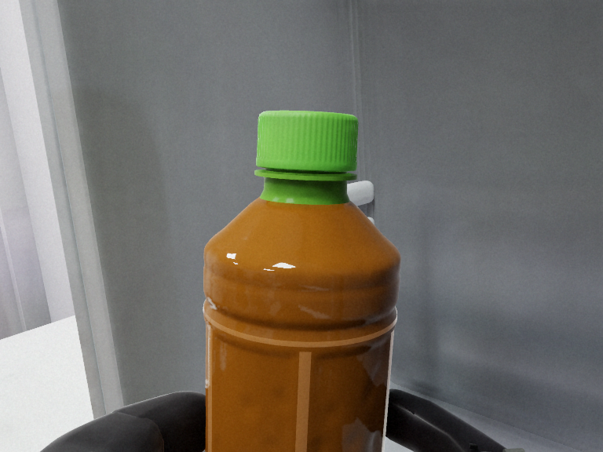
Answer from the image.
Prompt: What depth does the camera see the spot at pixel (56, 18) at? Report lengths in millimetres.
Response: 206 millimetres

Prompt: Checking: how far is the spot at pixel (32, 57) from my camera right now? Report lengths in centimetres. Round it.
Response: 23 centimetres

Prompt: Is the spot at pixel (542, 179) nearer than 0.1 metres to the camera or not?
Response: No

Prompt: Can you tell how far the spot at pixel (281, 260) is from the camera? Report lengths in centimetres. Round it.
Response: 12 centimetres

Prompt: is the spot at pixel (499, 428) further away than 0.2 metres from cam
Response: Yes

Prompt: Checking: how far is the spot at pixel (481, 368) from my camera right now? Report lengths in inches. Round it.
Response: 13 inches

